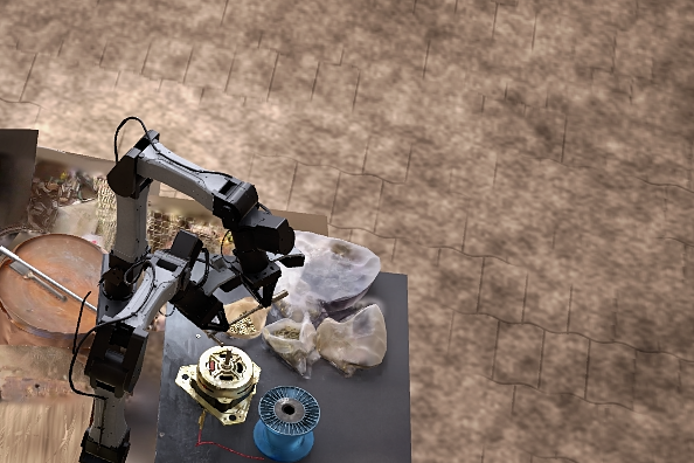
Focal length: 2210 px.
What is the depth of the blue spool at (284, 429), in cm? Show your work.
Real span ≈ 15.5 cm
Edges: (277, 461), (294, 387)
Span in the image = √((294 - 277)² + (461 - 387)²) = 76 px
Depth = focal length · real span / span in the image = 2210 · 15.5 / 76 = 450.7 cm
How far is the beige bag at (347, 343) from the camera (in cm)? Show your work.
Real span ≈ 15.9 cm
Edges: (317, 352), (386, 332)
Span in the image = √((386 - 317)² + (352 - 332)²) = 72 px
Depth = focal length · real span / span in the image = 2210 · 15.9 / 72 = 488.0 cm
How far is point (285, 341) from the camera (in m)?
4.628
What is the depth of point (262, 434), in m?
4.505
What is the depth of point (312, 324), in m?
4.666
